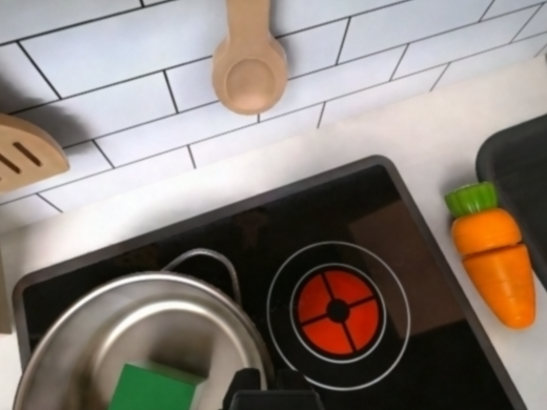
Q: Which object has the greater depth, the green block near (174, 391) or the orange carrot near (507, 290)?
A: The orange carrot is further away.
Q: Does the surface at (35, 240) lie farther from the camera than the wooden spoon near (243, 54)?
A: yep
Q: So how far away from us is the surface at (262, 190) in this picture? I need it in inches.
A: Around 11 in.
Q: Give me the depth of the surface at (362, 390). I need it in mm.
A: Depth: 240 mm.
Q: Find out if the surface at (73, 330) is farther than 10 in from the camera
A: nope
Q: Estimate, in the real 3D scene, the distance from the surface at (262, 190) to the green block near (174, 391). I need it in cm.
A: Roughly 14 cm.
